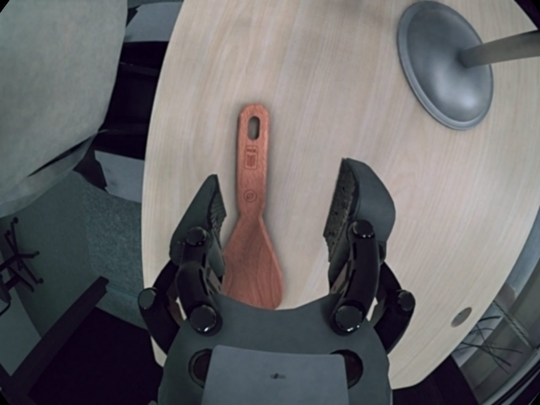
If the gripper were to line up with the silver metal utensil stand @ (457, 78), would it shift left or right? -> right
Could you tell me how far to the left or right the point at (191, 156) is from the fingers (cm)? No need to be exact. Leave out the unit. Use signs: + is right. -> -8
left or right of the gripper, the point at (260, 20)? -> left
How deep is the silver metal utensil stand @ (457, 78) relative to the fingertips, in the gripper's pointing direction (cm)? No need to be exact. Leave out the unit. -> 9
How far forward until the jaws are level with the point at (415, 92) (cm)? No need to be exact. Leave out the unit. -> 9
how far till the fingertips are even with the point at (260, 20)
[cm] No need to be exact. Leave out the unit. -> 13
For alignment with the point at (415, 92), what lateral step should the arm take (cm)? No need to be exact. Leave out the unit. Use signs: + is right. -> +13
